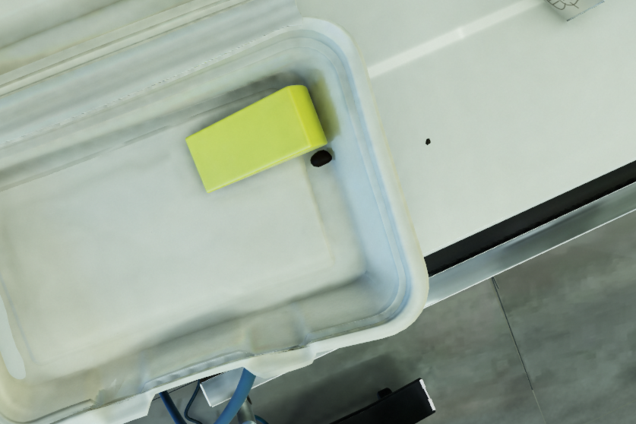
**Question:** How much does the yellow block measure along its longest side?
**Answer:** roughly 6.2 centimeters

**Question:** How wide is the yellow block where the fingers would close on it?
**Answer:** roughly 2.9 centimeters

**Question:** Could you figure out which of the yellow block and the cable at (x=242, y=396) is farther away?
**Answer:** the cable

